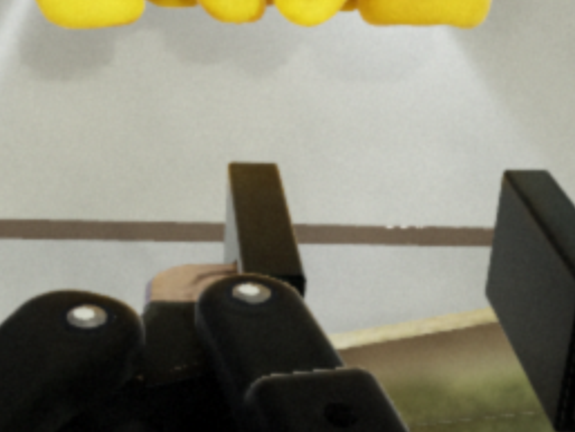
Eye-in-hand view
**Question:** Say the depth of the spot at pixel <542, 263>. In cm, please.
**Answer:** 15.2

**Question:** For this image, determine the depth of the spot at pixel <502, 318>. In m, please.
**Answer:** 0.169

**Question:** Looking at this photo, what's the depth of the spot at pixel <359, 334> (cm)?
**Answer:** 39.3

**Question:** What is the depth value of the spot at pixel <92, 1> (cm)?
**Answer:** 28.9

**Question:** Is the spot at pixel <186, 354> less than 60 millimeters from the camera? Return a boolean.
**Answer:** false

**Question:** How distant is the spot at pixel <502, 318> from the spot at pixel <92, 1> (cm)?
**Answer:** 16.2

